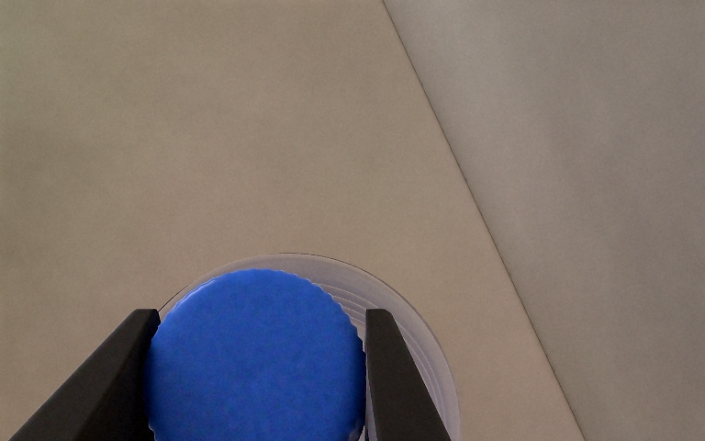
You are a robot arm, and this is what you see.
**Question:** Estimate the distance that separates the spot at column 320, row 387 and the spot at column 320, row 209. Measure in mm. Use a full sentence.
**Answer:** Between the spot at column 320, row 387 and the spot at column 320, row 209, the distance is 225 millimetres.

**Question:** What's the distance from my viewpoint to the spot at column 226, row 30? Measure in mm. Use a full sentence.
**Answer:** The estimated depth of the spot at column 226, row 30 from the camera is 347 millimetres.

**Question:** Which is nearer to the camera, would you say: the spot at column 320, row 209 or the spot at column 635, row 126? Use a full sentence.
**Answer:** Weighing the spot at column 320, row 209 against the spot at column 635, row 126 for camera distance, the nearer is the spot at column 635, row 126.

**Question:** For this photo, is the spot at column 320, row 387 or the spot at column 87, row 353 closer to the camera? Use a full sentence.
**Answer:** When the spot at column 320, row 387 and the spot at column 87, row 353 are compared by distance to the camera, the closer is the spot at column 320, row 387.

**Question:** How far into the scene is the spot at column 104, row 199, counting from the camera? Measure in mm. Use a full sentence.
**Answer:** From the viewpoint of this photo, the spot at column 104, row 199 is 321 millimetres away.

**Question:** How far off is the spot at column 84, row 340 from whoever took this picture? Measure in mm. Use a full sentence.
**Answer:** The camera sees the spot at column 84, row 340 at a depth of 302 millimetres.

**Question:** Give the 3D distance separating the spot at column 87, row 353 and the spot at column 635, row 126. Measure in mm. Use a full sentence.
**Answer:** In the real scene, the spot at column 87, row 353 and the spot at column 635, row 126 are separated by 222 millimetres, point to point.

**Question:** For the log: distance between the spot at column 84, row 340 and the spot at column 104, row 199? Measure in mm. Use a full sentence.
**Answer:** The actual distance between the spot at column 84, row 340 and the spot at column 104, row 199 is close to 59 millimetres.

